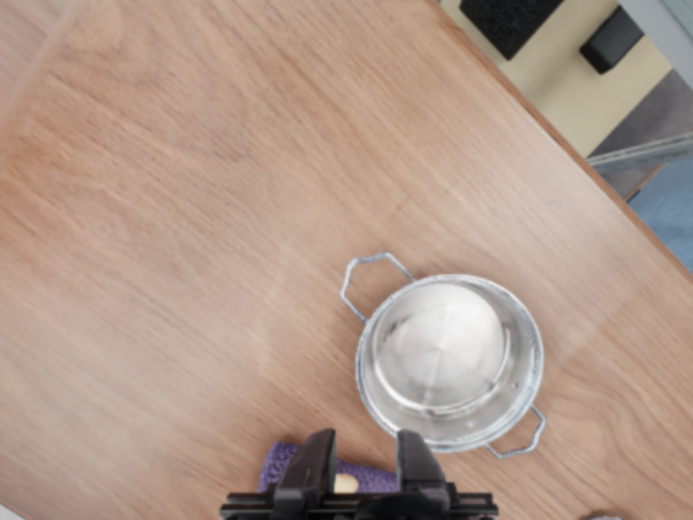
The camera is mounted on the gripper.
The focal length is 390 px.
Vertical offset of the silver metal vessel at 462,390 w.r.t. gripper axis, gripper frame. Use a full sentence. According to the wrist camera, the silver metal vessel at 462,390 sits relative to the claw's center line at 0.7 centimetres up.
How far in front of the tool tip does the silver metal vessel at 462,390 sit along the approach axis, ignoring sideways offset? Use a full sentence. The axial distance from the jaws to the silver metal vessel at 462,390 is 5.6 centimetres.
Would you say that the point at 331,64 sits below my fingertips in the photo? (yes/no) No.
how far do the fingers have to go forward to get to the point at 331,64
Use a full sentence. Only counting the approach direction, the point at 331,64 is forward of the fingertip plane by 4.7 centimetres.
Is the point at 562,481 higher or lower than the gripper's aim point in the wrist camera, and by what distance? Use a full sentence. The vertical component of the point at 562,481's offset from the gripper axis, in the wrist image, is 6.0 centimetres down.
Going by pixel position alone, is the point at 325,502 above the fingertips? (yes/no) No.
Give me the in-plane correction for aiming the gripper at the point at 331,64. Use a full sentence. The horizontal and vertical correction to target the point at 331,64 is 1.8 centimetres to the left and 19.0 centimetres up.
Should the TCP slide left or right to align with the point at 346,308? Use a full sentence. From the hand's current position, the point at 346,308 is to the left.
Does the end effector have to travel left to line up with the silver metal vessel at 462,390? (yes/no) No
